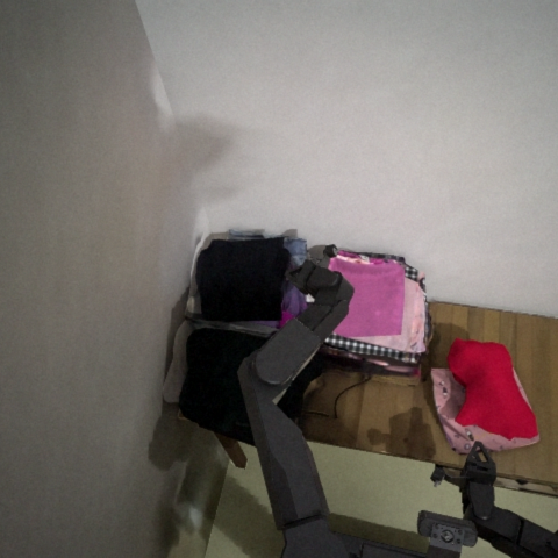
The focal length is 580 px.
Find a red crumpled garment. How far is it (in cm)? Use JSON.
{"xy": [487, 390], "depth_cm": 150.9}
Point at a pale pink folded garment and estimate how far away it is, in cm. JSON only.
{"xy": [415, 342], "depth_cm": 154.6}
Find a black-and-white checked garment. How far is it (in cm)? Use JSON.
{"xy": [343, 341], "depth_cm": 158.4}
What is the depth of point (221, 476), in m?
2.313
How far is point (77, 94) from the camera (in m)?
0.965
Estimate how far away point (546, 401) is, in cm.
163.3
